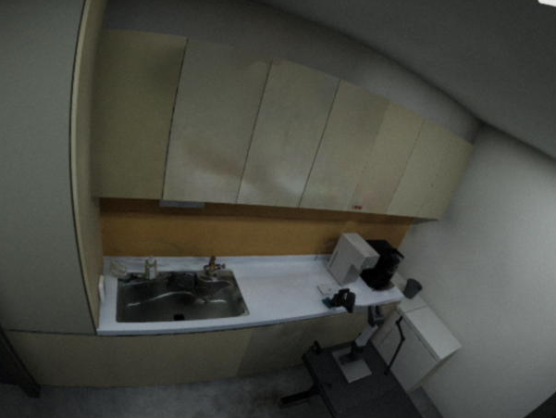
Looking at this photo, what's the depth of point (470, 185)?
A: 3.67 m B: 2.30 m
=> B
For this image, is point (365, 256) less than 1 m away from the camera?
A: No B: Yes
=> A
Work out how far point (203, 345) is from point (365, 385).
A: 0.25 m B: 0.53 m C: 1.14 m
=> C
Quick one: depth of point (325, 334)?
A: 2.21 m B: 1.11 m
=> A
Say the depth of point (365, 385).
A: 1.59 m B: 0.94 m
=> A
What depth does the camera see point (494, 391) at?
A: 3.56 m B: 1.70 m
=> B
